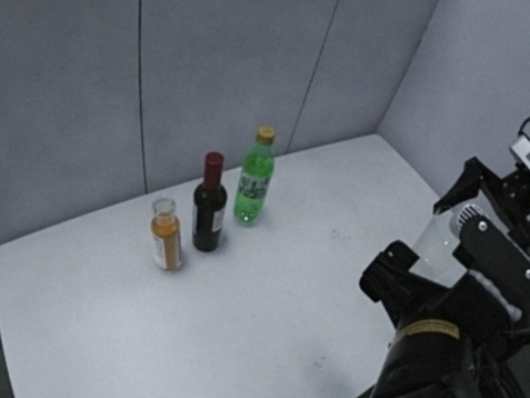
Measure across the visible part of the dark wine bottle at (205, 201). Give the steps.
True span ≈ 5.8 cm
Opposite edges: (193, 201), (226, 203)
Apparent span = √((226 − 193)² + (203 − 201)²) = 33 px
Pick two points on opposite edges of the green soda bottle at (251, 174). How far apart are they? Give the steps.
True span ≈ 6.1 cm
Opposite edges: (240, 171), (271, 179)
Apparent span = √((271 − 240)² + (179 − 171)²) = 32 px
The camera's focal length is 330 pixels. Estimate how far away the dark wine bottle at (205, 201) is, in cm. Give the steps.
Depth = focal length × true span ÷ apparent span = 330 × 5.8 ÷ 33 = 58.0 cm
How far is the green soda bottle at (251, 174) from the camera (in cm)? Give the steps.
Depth = focal length × true span ÷ apparent span = 330 × 6.1 ÷ 32 = 62.9 cm
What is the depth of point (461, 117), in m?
0.75
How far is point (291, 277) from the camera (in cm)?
66.6
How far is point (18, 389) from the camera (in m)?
0.44
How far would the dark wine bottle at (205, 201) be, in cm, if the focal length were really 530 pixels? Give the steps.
Depth = focal length × true span ÷ apparent span = 530 × 5.8 ÷ 33 = 93.2 cm
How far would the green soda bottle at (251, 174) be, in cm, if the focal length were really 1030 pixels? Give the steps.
Depth = focal length × true span ÷ apparent span = 1030 × 6.1 ÷ 32 = 196.3 cm
